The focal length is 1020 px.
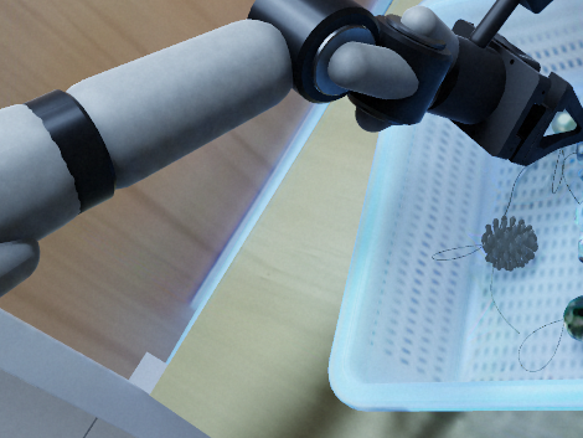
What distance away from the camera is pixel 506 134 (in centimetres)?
68.4

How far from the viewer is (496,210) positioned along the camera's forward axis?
0.794 metres

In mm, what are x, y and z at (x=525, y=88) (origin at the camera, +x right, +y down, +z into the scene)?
(157, -88, 676)

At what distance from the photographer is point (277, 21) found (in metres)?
0.588

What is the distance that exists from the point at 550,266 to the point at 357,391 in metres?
0.188

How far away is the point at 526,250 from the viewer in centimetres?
73.0

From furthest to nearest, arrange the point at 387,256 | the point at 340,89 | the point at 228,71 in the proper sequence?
the point at 387,256, the point at 340,89, the point at 228,71

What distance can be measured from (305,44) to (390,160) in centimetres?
19.0

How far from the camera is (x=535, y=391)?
0.582 metres

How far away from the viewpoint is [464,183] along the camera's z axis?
0.801m

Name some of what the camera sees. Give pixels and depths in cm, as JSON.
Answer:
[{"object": "pinecone ornament", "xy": [500, 251], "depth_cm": 74.0}]

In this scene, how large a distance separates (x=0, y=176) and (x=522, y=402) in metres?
0.308

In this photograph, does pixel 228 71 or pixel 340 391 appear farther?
pixel 340 391

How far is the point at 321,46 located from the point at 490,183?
283 millimetres

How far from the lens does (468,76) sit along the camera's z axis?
2.200ft

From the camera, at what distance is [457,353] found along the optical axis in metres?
0.750

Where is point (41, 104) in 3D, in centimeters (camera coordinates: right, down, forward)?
(-12.5, -5.8, 53.0)

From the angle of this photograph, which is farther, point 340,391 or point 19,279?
point 340,391
